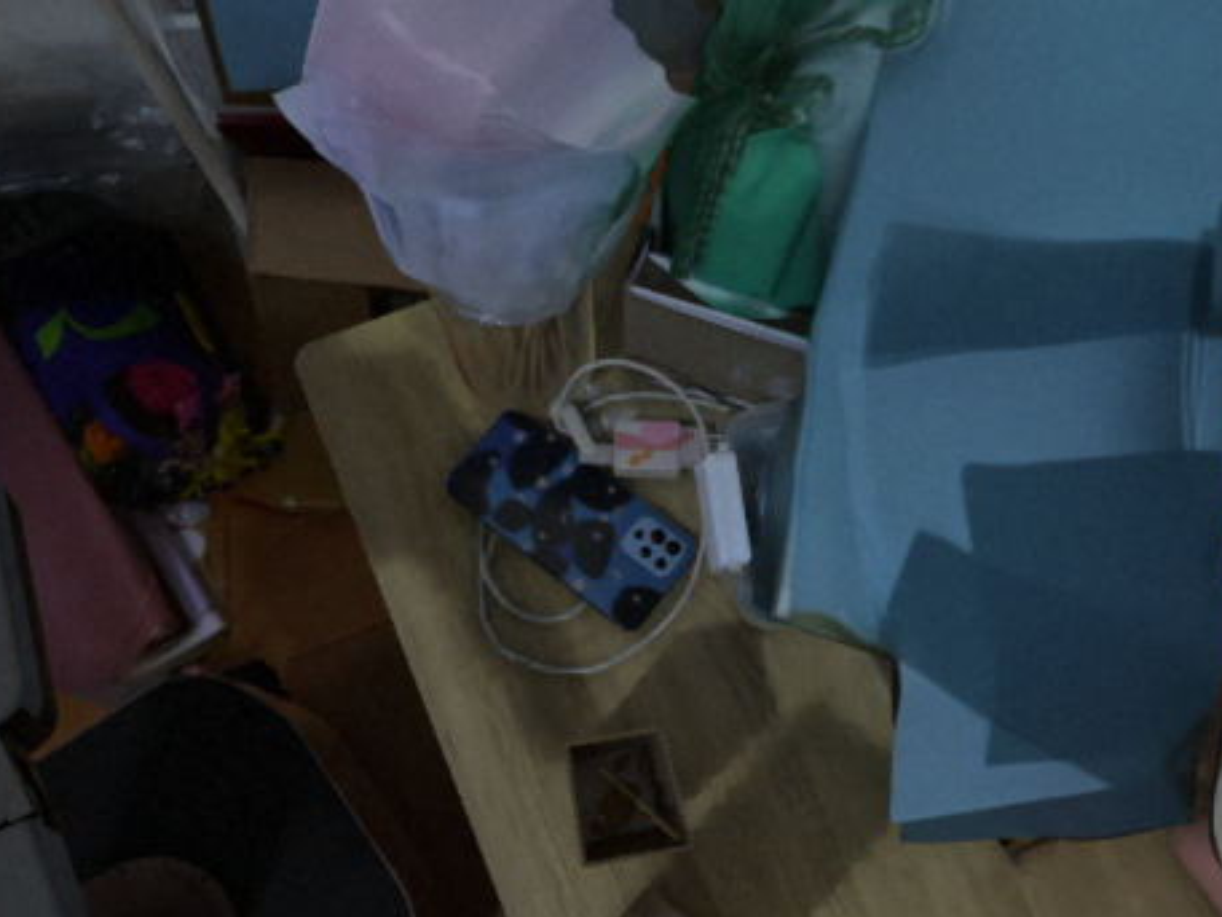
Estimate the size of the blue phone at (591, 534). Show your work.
Physical size: about 17.1 cm
Endpoints: (474, 444), (666, 592)
Apparent size = sqrt((666 - 474)^2 + (592 - 444)^2) = 242 px
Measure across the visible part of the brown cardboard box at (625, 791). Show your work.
Physical size: about 6.5 cm
Endpoints: (615, 734), (637, 857)
Apparent size = sqrt((637 - 615)^2 + (857 - 734)^2) = 125 px
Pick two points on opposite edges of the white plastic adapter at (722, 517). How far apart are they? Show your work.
Physical size: about 6.9 cm
Endpoints: (713, 453), (730, 565)
Apparent size = sqrt((730 - 713)^2 + (565 - 453)^2) = 113 px
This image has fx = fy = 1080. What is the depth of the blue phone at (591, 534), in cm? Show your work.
Depth = focal length * physical size / apparent size = 1080 * 17.1 / 242 = 76.3 cm
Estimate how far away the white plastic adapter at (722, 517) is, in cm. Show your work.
Depth = focal length * physical size / apparent size = 1080 * 6.9 / 113 = 65.9 cm
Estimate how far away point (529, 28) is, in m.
0.455
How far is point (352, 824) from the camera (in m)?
1.197
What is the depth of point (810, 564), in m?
0.633
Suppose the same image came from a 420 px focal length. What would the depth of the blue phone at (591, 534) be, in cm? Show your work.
Depth = focal length * physical size / apparent size = 420 * 17.1 / 242 = 29.7 cm
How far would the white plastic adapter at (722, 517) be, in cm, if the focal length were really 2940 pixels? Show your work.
Depth = focal length * physical size / apparent size = 2940 * 6.9 / 113 = 179.5 cm
